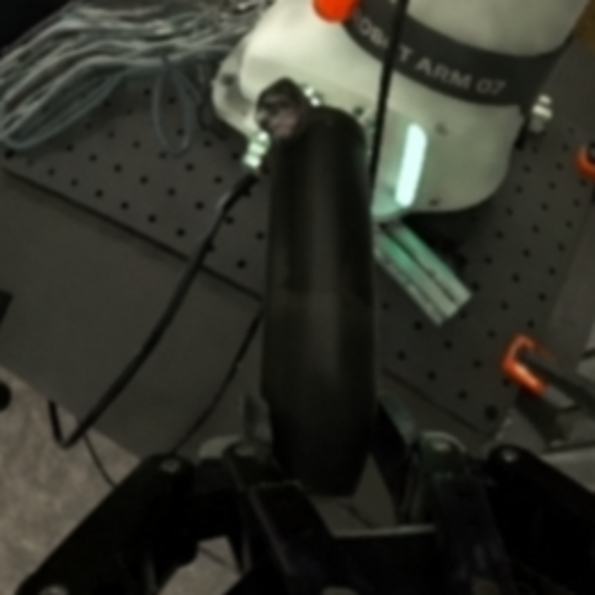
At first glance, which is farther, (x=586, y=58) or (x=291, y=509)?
(x=586, y=58)

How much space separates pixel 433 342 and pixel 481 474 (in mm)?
236

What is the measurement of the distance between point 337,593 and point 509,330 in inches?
12.92

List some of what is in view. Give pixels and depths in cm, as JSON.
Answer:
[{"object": "black cylinder", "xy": [339, 417], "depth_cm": 14.6}]

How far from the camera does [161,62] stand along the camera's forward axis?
386 mm

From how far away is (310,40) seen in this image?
29.2 cm

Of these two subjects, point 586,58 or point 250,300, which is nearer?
point 250,300

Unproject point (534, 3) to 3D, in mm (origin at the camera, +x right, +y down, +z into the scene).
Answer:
(106, -135, 195)

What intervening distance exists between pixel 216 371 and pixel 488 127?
0.238m

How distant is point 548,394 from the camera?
36.3 cm

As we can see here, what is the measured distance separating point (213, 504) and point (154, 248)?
0.295 metres

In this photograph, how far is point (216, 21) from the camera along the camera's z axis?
1.341 ft

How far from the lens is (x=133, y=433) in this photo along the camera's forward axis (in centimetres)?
33.8

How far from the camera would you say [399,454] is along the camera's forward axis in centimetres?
14.1

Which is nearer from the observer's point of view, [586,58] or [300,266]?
[300,266]

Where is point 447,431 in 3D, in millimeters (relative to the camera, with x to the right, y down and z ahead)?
(108, 91, 352)

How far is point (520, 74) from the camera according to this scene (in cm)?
23.6

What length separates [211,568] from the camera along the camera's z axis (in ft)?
3.815
